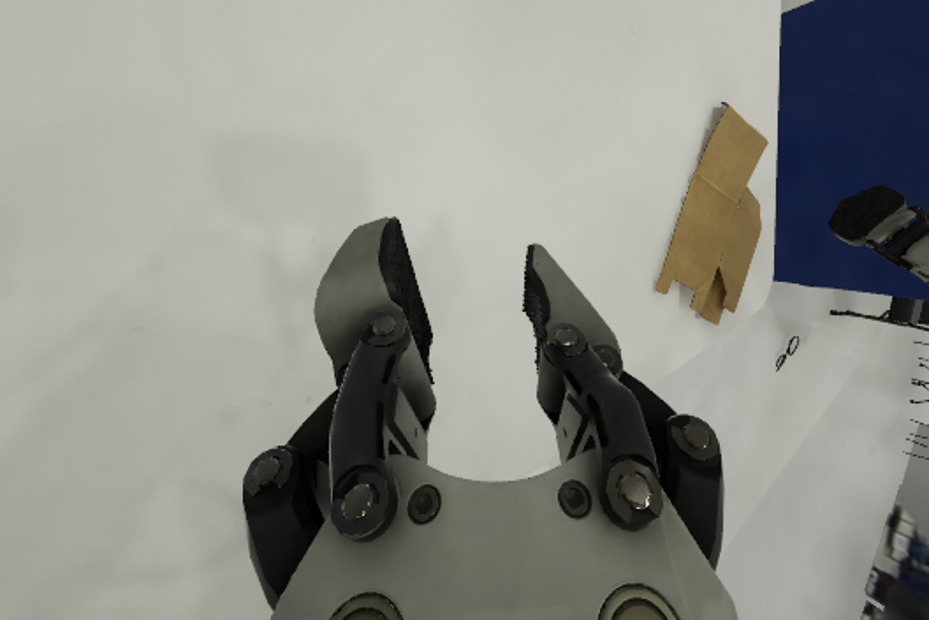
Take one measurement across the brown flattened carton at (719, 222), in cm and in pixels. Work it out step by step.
True size: about 22.0 cm
Opposite edges: (691, 309), (752, 126)
Size in the image = sqrt((752 - 691)^2 + (309 - 126)^2) = 193 px
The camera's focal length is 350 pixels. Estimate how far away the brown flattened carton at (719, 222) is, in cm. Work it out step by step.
Distance = focal length * true size / size in the image = 350 * 22.0 / 193 = 39.9 cm
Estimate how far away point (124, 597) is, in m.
0.169
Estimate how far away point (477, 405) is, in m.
0.268
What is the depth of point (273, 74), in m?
0.175
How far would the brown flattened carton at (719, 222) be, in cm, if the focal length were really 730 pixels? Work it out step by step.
Distance = focal length * true size / size in the image = 730 * 22.0 / 193 = 83.2 cm
